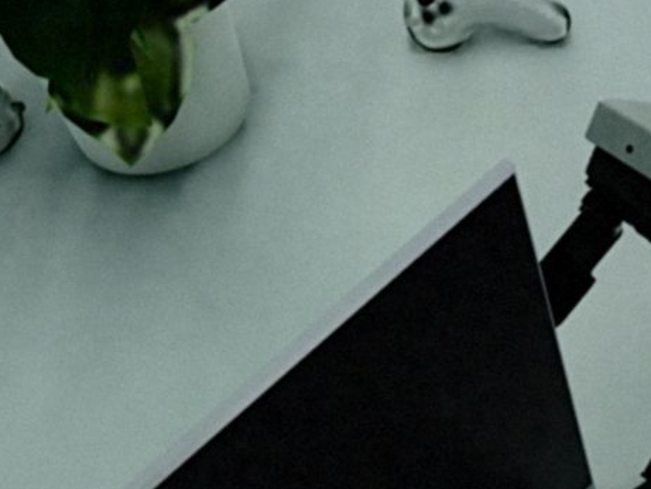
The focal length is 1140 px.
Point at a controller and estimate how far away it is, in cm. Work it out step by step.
Location: (462, 4)
Endpoints: (403, 13), (556, 1)
Size in pixels = √((556 − 403)² + (13 − 1)²) = 153 px
Physical size ≈ 11.6 cm
Distance from the camera = focal length × physical size / size in pixels = 1140 × 11.6 / 153 = 86.4 cm
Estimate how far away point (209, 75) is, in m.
0.80
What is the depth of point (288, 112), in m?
0.86
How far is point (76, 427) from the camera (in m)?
0.71
